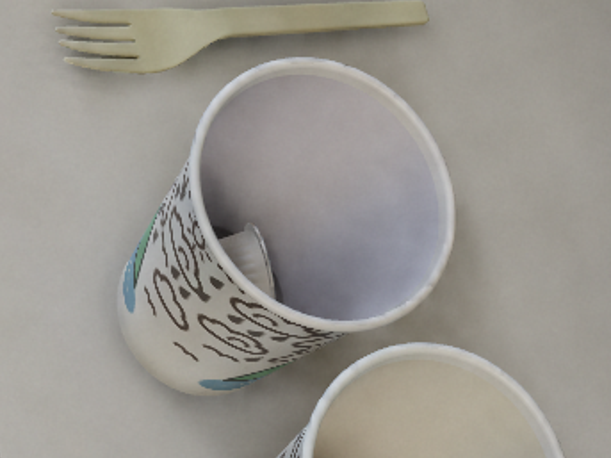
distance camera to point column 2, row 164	88.5 centimetres
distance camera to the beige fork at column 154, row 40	92.3 centimetres
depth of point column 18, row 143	89.0 centimetres
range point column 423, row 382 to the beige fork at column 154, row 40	18.6 centimetres
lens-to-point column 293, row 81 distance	81.6 centimetres
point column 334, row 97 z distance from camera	82.5 centimetres
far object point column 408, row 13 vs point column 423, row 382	point column 408, row 13
